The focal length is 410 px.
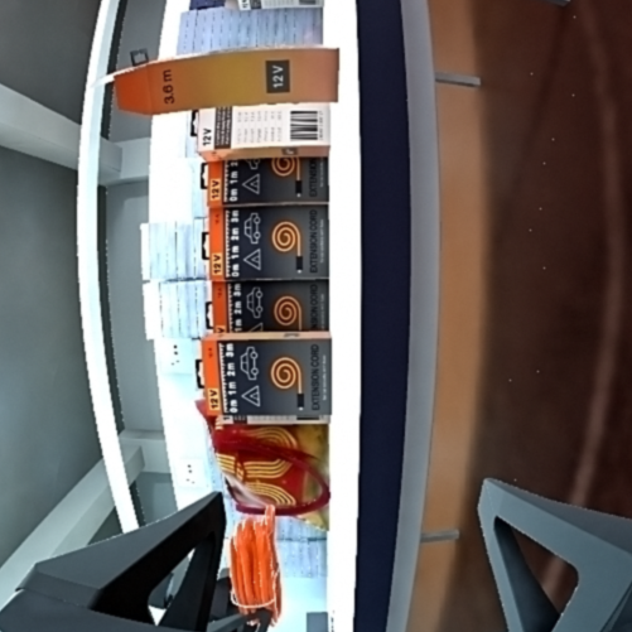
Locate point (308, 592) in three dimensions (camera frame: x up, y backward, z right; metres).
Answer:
(-0.895, -1.107, -0.031)

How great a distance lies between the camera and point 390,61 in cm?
18.5

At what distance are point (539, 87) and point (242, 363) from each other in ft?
4.427

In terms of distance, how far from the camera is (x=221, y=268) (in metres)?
0.561

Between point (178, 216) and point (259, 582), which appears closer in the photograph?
point (259, 582)

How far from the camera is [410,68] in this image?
25.2 cm

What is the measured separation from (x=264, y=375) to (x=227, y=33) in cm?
76.8

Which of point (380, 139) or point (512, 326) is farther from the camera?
point (512, 326)

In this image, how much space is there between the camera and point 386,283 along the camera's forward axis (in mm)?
201

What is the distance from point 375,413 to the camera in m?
0.211

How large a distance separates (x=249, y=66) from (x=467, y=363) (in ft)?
6.220

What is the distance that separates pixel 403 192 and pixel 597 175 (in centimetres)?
105.1

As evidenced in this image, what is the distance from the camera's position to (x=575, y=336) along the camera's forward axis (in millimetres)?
1032

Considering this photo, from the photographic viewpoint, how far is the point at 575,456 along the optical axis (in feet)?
3.227

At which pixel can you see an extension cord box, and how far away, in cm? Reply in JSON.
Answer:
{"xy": [245, 179], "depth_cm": 53.9}

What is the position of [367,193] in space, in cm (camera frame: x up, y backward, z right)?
(6.1, -19.5, 2.5)

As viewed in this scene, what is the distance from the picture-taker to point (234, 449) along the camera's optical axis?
0.645 metres

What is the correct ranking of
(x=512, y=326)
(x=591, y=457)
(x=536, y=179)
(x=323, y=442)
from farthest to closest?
1. (x=512, y=326)
2. (x=536, y=179)
3. (x=591, y=457)
4. (x=323, y=442)

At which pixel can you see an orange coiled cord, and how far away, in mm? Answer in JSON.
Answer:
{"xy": [259, 549], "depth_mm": 326}
